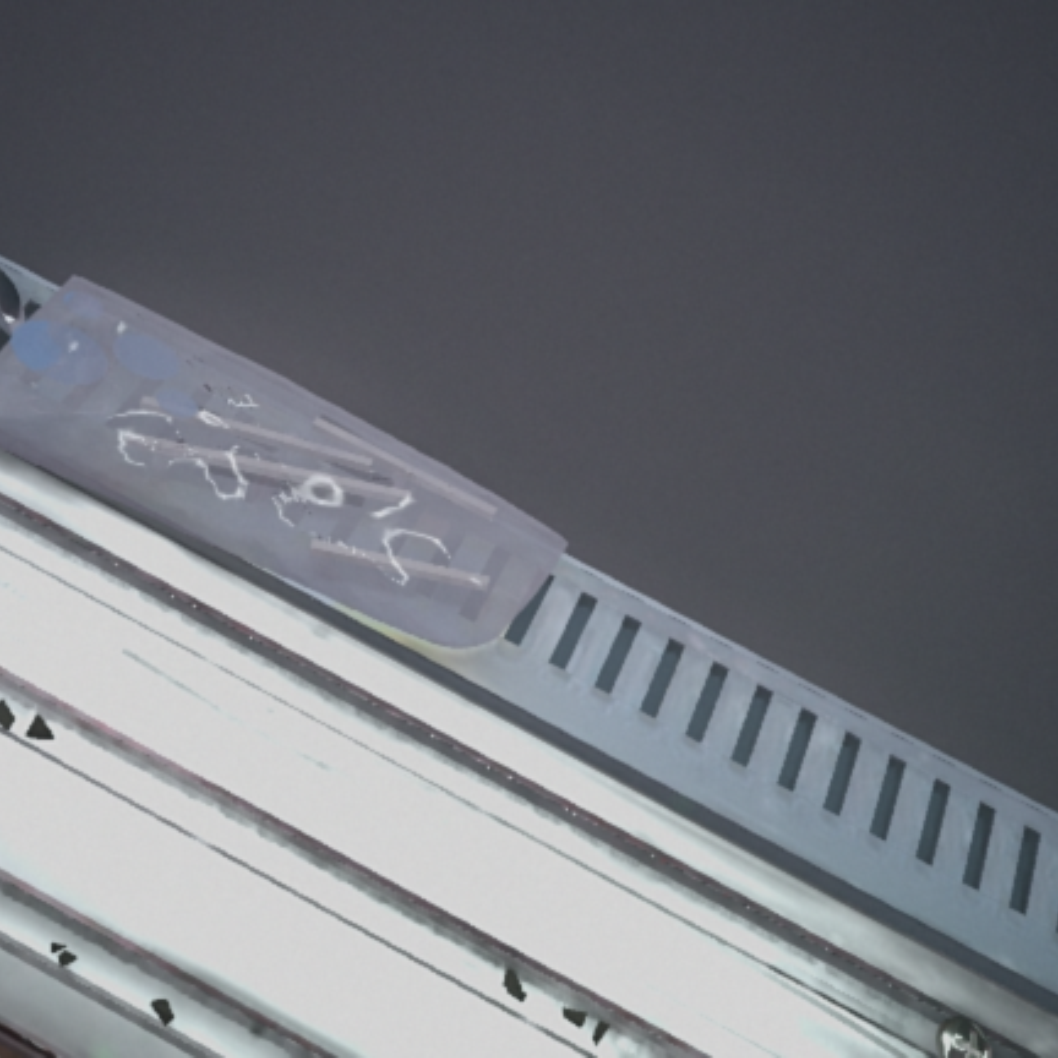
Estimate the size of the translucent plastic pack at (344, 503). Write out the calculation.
True size ≈ 12.5 cm
Edges: (5, 345), (536, 593)
Apparent size = √((536 - 5)² + (593 - 345)²) = 586 px
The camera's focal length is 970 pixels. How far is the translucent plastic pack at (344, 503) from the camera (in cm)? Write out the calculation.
Distance = focal length × true size / apparent size = 970 × 12.5 / 586 = 20.7 cm
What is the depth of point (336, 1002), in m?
0.175
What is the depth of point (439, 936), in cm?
19.1
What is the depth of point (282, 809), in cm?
18.7
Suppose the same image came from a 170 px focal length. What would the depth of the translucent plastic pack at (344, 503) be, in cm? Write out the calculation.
Distance = focal length × true size / apparent size = 170 × 12.5 / 586 = 3.6 cm
